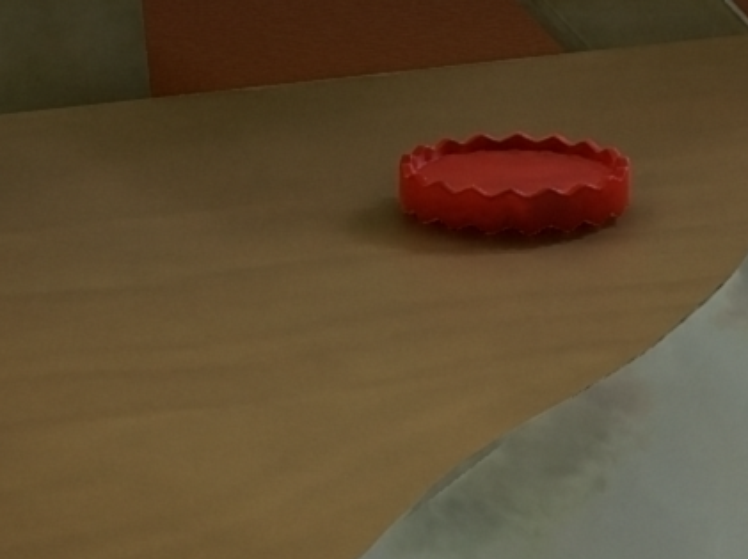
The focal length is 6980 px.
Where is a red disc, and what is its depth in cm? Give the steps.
Position in the image: (569, 176)
Opposite edges: (398, 182), (630, 182)
Span in pixels = 630 − 398 = 232 px
True span ≈ 3.2 cm
Distance = focal length × true span ÷ span in pixels = 6980 × 3.2 ÷ 232 = 96.3 cm
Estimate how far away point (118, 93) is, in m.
1.053
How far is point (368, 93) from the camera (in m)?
1.017
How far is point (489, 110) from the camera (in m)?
1.008
